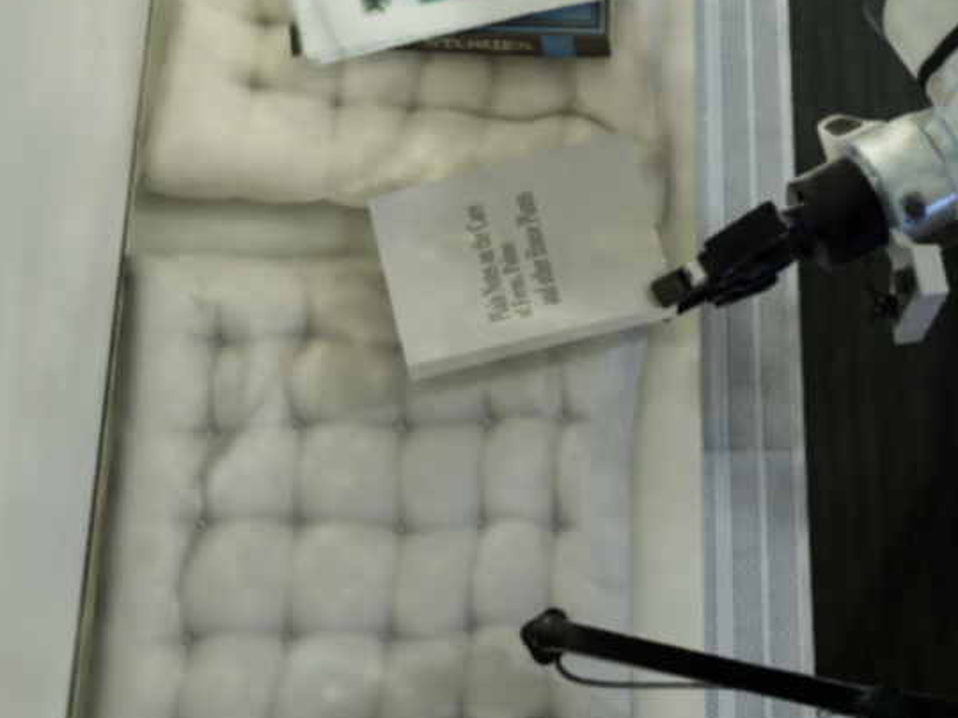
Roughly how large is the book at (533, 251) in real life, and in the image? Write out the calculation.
Physical size ≈ 20.3 cm
Endpoints: (388, 288), (654, 221)
Size in the image = √((654 − 388)² + (288 − 221)²) = 274 px
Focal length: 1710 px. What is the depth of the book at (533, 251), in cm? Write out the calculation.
Depth = focal length × physical size ÷ size in the image = 1710 × 20.3 ÷ 274 = 126.7 cm
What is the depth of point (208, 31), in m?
1.42
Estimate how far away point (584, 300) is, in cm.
125.0
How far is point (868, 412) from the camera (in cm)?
212.1
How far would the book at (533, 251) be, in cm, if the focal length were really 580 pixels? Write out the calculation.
Depth = focal length × physical size ÷ size in the image = 580 × 20.3 ÷ 274 = 43.0 cm
